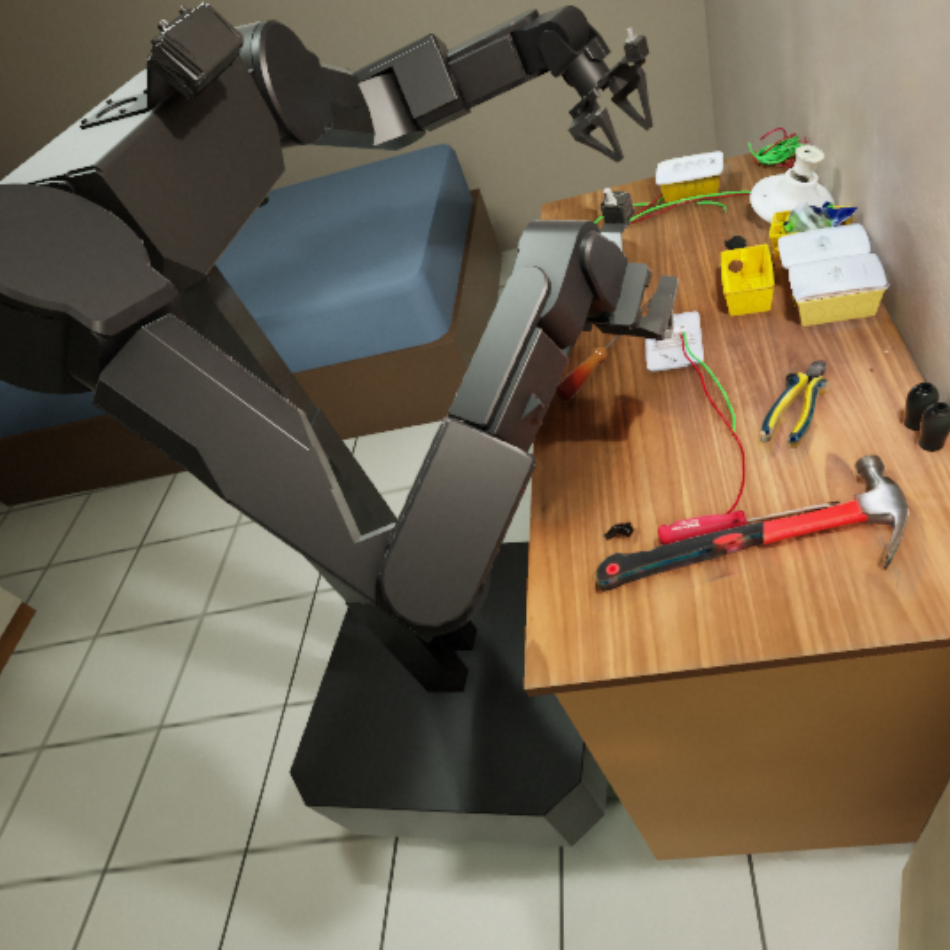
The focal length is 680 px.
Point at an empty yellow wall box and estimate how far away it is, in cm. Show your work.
Position in the image: (738, 293)
Edges: (723, 284), (774, 276)
Apparent size = sqrt((774 - 723)^2 + (284 - 276)^2) = 52 px
Actual size: about 8.2 cm
Depth = focal length * actual size / apparent size = 680 * 8.2 / 52 = 107.2 cm
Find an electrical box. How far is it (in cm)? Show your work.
Position in the image: (844, 279)
Edges: (835, 259), (844, 320)
Apparent size = sqrt((844 - 835)^2 + (320 - 259)^2) = 62 px
Actual size: about 8.7 cm
Depth = focal length * actual size / apparent size = 680 * 8.7 / 62 = 95.4 cm
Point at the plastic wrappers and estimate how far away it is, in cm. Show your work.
Position in the image: (800, 218)
Edges: (788, 217), (855, 210)
Apparent size = sqrt((855 - 788)^2 + (217 - 210)^2) = 67 px
Actual size: about 10.7 cm
Depth = focal length * actual size / apparent size = 680 * 10.7 / 67 = 108.6 cm
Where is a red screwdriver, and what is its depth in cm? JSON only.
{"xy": [679, 530], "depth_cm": 76.9}
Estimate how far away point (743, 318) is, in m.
1.018
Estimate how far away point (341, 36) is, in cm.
239.5
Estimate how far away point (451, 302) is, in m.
2.227
